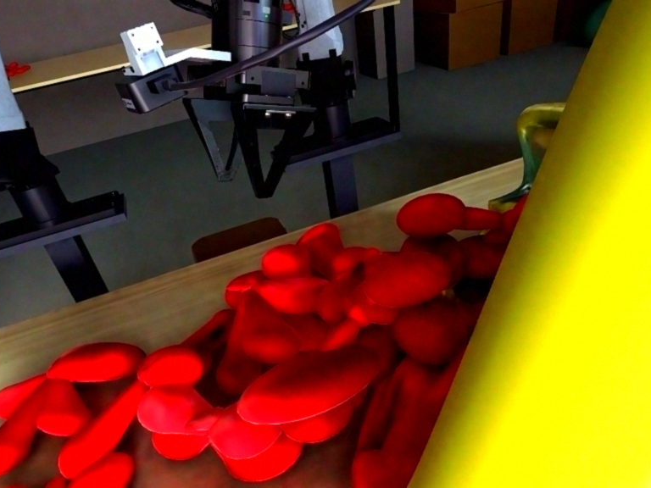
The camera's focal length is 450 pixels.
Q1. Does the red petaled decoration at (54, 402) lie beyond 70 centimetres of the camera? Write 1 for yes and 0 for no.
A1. 0

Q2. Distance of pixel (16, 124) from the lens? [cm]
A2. 55.5 centimetres

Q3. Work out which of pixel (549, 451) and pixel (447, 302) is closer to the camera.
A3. Pixel (549, 451)

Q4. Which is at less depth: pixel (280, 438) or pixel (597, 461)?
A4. Pixel (597, 461)

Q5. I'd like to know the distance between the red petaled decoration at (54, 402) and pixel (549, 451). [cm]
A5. 36.8 centimetres

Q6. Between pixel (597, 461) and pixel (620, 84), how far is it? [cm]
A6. 7.4 centimetres

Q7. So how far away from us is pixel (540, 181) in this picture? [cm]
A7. 10.5 centimetres

